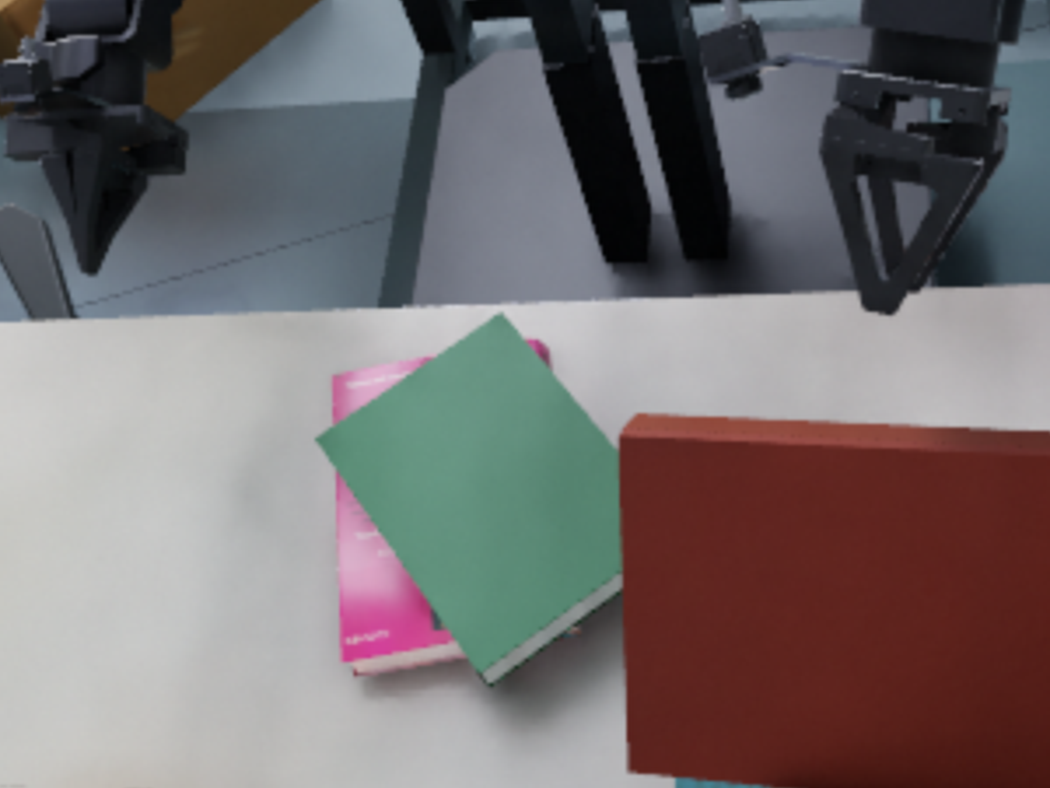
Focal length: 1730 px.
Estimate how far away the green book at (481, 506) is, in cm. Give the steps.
Actual span ≈ 16.8 cm
Edge pixels: (401, 563), (597, 426)
Apparent span = √((597 - 401)² + (563 - 426)²) = 239 px
Depth = focal length × actual span / apparent span = 1730 × 16.8 / 239 = 121.6 cm
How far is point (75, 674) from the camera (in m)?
1.276
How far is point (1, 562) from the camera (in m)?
1.341
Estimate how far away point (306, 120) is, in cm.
255.6
